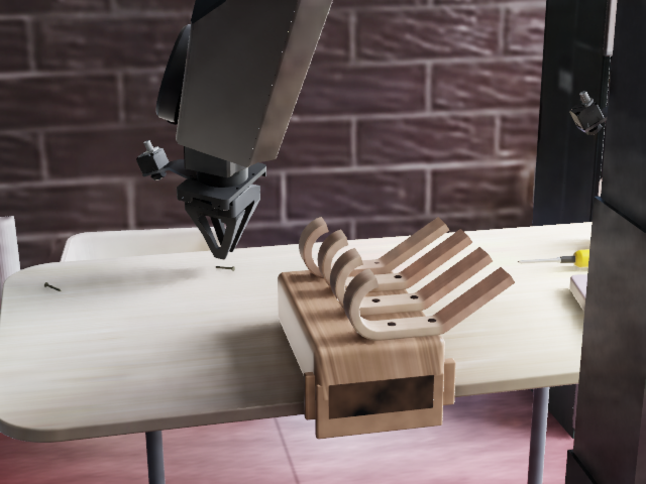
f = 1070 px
**Question:** Between the curved wooden hook near 400,283 and the spot at pixel 254,431, which is nearer the lens?
(A) the curved wooden hook near 400,283
(B) the spot at pixel 254,431
**Answer:** A

**Question:** In terms of distance to the camera, which is greater: the brown wooden block near 346,369 or the spot at pixel 116,139?
(A) the spot at pixel 116,139
(B) the brown wooden block near 346,369
**Answer:** A

**Question:** Which is the closer of the two, the spot at pixel 167,372 or the spot at pixel 456,110?
(A) the spot at pixel 456,110
(B) the spot at pixel 167,372
**Answer:** B

